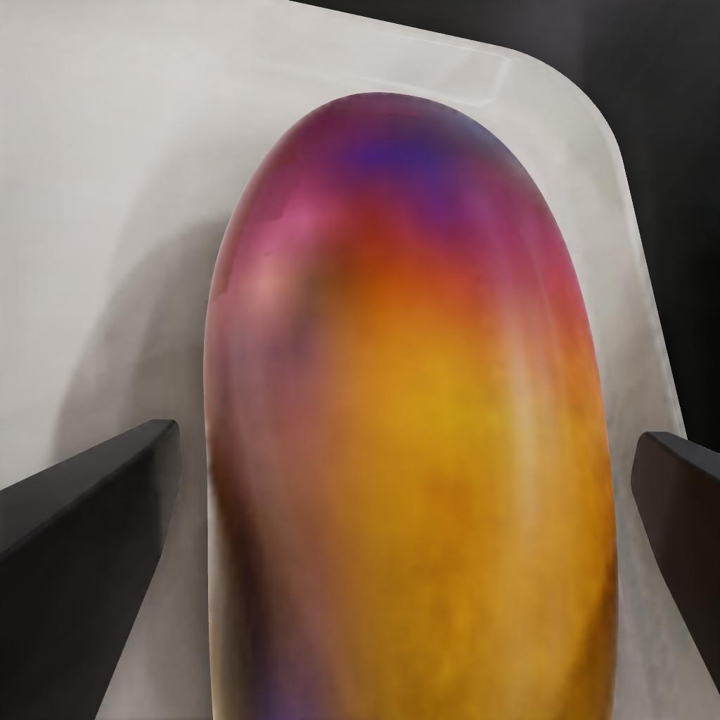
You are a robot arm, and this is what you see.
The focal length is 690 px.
Question: From this vantage point, how far off is the mango @ (365,231)?
(A) 95 mm (B) 57 mm
Answer: (A) 95 mm

Question: What distance is point (26,548) from the camera at?
(A) 43 mm (B) 67 mm (C) 104 mm
Answer: (B) 67 mm

Question: Which one is farther, camera-wise: point (76,33) or point (546,673)?
(A) point (546,673) (B) point (76,33)
Answer: (B) point (76,33)

Question: Compute the depth of point (713,259) in camera coordinates.
(A) 196 mm (B) 46 mm (C) 95 mm
Answer: (A) 196 mm

Question: If you measured straight from the mango @ (365,231) to point (349,209) with a ruler, what would you get? I need it in millimeters.
Answer: 5 mm

Question: Estimate the camera's range to point (349,209).
(A) 180 mm (B) 97 mm
Answer: (B) 97 mm

